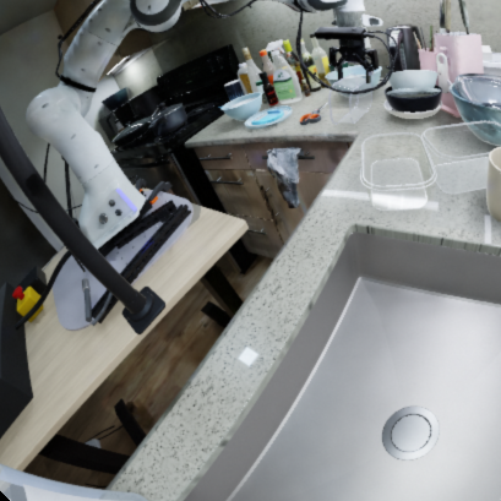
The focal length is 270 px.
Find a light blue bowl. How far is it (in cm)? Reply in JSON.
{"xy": [240, 110], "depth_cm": 99.7}
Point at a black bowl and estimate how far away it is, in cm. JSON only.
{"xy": [404, 104], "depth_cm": 60.3}
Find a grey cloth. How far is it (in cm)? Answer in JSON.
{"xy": [289, 177], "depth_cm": 88.0}
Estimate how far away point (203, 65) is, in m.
1.35
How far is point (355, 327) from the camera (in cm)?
44.4
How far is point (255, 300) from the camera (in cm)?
37.6
